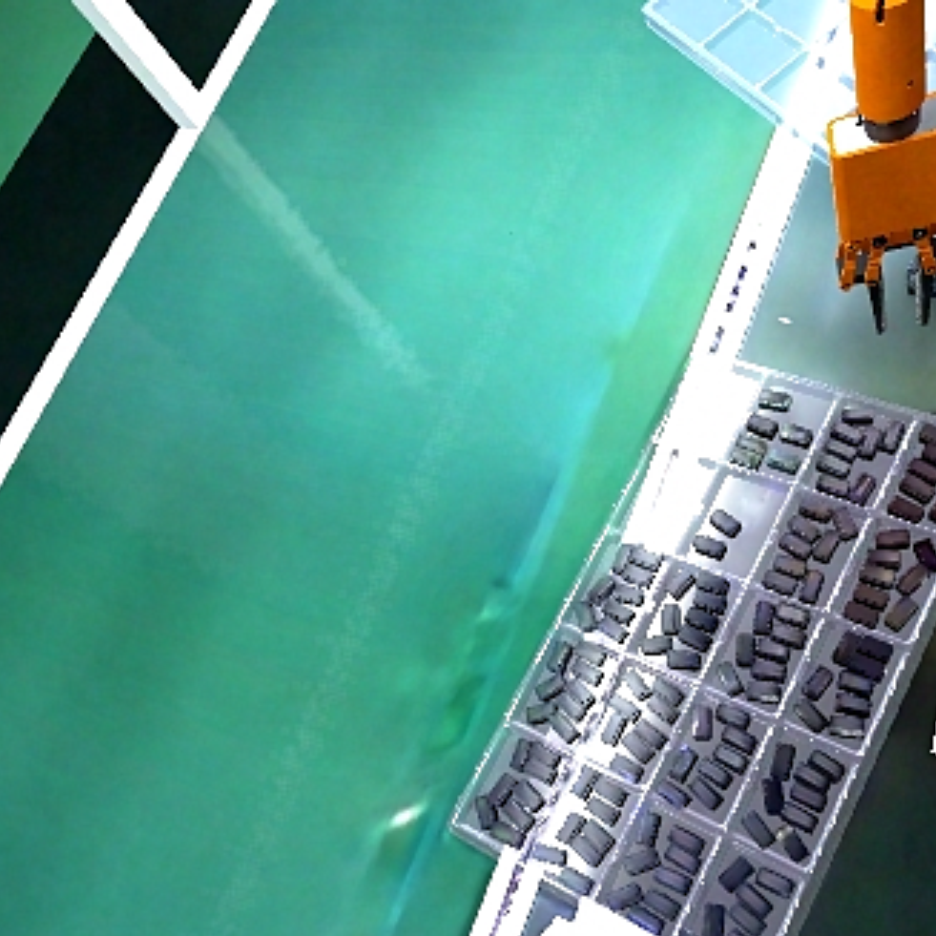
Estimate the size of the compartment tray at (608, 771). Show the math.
Actual size ≈ 48.4 cm
Edges: (609, 909), (840, 389)
Size in the image = sqrt((840 - 609)^2 + (909 - 389)^2) = 569 px
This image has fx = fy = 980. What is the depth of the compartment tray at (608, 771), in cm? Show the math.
Distance from the camera = focal length * actual size / size in the image = 980 * 48.4 / 569 = 83.4 cm
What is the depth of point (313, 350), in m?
1.11
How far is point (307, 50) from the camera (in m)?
1.32
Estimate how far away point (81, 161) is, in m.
1.41
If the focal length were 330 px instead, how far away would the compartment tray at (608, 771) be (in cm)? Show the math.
Distance from the camera = focal length * actual size / size in the image = 330 * 48.4 / 569 = 28.1 cm
